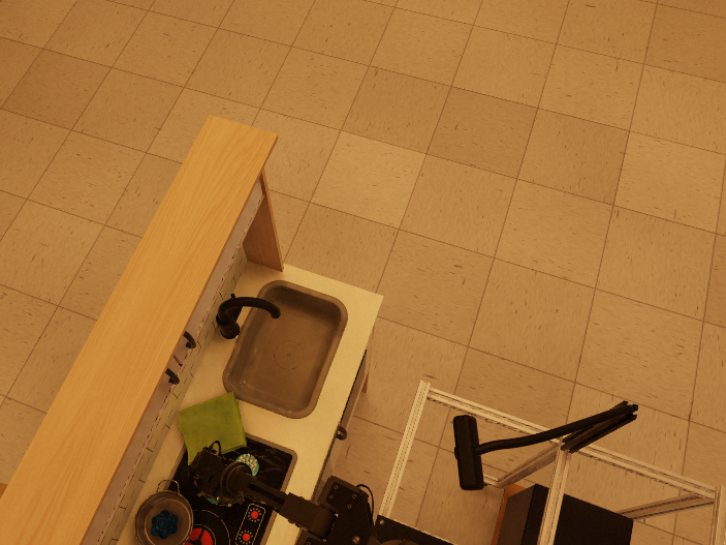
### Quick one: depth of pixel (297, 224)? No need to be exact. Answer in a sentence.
The estimated depth of pixel (297, 224) from the camera is 2.1 meters.

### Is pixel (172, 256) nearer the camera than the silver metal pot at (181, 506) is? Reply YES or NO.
YES

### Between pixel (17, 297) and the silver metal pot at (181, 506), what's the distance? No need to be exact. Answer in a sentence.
The distance from pixel (17, 297) to the silver metal pot at (181, 506) is 1.2 meters.

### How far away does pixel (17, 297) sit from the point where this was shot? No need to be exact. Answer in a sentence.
From where the picture was taken, pixel (17, 297) is about 2.0 meters away.

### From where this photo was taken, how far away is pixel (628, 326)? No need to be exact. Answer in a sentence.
In this image, the depth of pixel (628, 326) is roughly 2.0 meters.

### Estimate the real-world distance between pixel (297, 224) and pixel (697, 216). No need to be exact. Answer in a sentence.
The straight-line distance between pixel (297, 224) and pixel (697, 216) is 1.2 meters.

